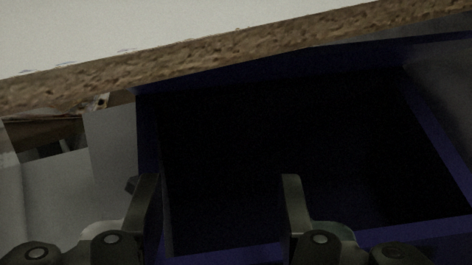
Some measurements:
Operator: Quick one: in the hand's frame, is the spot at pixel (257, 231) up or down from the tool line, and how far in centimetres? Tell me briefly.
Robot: Go 11.9 centimeters down.
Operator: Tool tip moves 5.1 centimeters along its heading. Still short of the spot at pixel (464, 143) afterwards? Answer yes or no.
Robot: yes
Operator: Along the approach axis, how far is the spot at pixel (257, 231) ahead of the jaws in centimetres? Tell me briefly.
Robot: Estimated 15.3 centimeters.
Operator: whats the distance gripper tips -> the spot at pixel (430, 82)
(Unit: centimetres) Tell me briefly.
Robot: Roughly 20.1 centimeters.
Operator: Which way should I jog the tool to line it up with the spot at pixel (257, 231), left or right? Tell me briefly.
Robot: Should be right.
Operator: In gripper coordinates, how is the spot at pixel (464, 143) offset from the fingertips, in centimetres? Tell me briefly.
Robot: You'd move 14.2 centimeters right, 3.7 centimeters down and 12.4 centimeters forward.
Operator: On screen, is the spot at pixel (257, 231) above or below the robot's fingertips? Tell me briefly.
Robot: In the photo, the spot at pixel (257, 231) is below the robot's fingertips.
